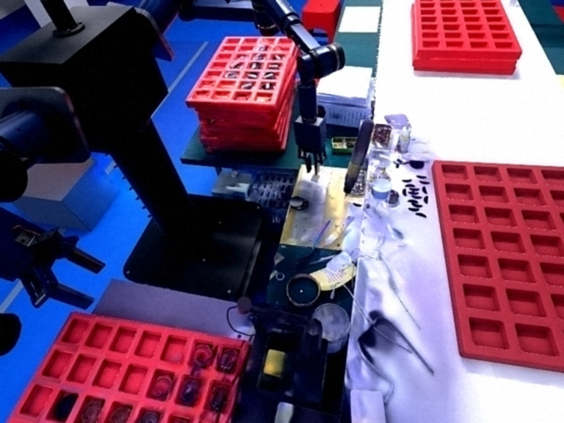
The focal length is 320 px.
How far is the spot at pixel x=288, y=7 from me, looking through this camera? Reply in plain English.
Maybe 82.8 cm.

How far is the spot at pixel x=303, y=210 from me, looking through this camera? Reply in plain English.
Maybe 98.3 cm.

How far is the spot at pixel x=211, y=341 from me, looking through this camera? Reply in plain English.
Maybe 82.7 cm.

